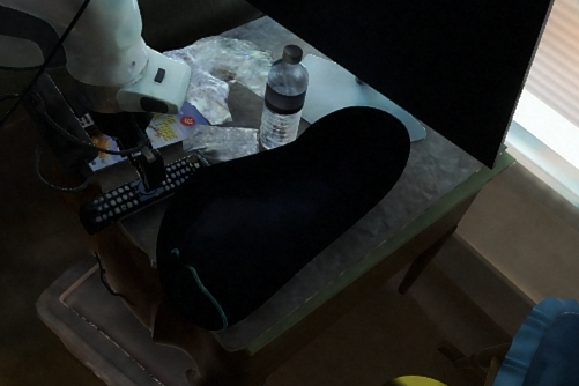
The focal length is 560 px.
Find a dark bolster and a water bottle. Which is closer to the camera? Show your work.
Dark bolster: at (258, 214), depth ≈ 66.0 cm
Water bottle: at (282, 101), depth ≈ 84.5 cm
Compare the depths: 66.0 < 84.5
Answer: dark bolster
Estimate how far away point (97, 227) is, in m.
0.792
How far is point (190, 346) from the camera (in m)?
0.913
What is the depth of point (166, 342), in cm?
93.6
